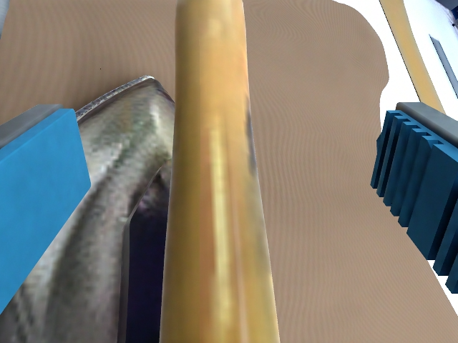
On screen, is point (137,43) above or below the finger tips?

above

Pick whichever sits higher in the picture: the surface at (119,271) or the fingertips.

the fingertips

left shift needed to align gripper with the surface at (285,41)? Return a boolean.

false

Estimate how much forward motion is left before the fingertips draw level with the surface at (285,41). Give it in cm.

28.5

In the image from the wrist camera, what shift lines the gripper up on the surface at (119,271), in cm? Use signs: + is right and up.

(-4.5, -6.7)

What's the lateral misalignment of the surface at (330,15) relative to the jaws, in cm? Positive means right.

12.8

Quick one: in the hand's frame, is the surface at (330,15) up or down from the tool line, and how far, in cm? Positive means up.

1.1

